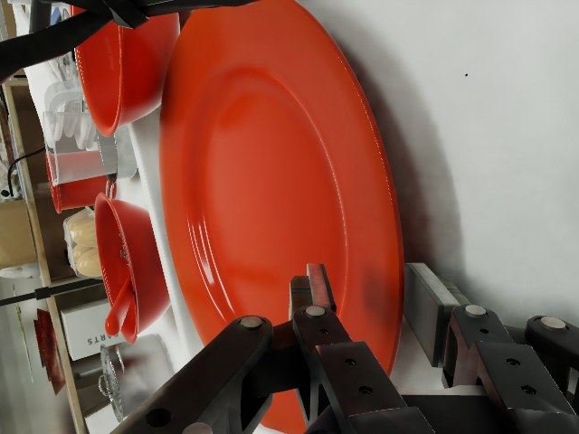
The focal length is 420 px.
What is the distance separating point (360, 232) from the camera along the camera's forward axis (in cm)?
17.1

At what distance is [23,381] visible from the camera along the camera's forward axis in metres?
1.568

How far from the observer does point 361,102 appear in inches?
5.99

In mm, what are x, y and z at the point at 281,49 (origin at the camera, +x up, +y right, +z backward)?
(76, -4, -193)

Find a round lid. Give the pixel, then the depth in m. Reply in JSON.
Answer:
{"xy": [114, 391], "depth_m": 0.511}

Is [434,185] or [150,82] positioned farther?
[150,82]

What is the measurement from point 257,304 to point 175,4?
8.69 inches

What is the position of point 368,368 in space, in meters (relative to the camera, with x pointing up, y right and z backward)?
(-0.032, 0.017, -0.091)

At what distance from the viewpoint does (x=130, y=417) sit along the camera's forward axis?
8.2 cm

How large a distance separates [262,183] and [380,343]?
122mm

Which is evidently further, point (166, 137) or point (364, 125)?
point (166, 137)

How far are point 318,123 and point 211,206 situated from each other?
160 millimetres

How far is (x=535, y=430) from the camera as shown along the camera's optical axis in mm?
72

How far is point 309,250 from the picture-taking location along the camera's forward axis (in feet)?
0.742

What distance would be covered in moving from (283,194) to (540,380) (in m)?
0.165

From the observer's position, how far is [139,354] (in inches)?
20.53

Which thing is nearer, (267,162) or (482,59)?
(482,59)

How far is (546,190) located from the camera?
0.130 metres

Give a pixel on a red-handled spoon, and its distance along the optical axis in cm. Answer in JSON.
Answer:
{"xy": [118, 311], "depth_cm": 34.1}
